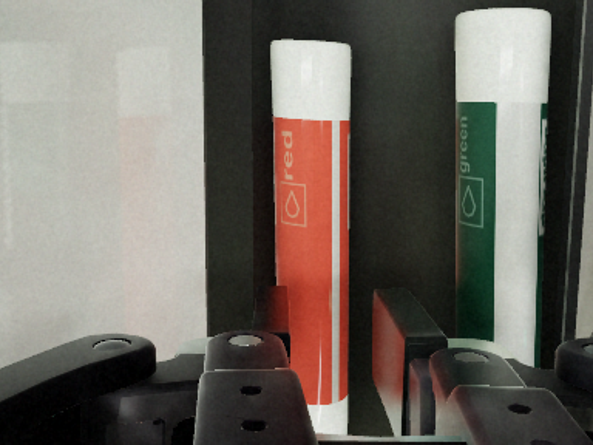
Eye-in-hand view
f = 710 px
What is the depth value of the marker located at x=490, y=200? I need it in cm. 13.2
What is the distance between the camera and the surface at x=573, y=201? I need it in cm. 12.5
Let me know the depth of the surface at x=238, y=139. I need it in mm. 161
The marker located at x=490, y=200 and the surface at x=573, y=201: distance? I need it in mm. 14
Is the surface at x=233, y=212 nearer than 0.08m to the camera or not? No.
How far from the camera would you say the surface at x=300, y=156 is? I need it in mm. 152
